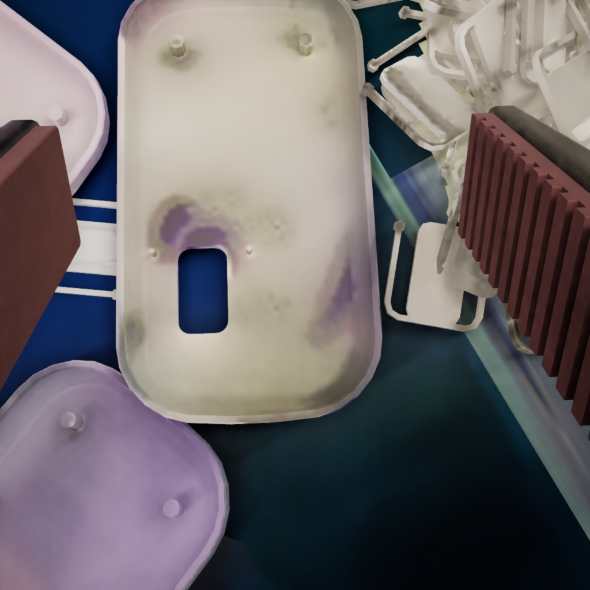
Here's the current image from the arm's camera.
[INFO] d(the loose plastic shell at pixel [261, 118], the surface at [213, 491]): 7.3 cm
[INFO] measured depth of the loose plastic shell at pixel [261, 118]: 13.2 cm
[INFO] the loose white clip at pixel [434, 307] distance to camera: 12.7 cm
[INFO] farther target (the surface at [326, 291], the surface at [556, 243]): the surface at [326, 291]
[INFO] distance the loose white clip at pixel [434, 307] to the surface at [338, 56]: 5.5 cm
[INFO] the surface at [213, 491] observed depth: 11.8 cm
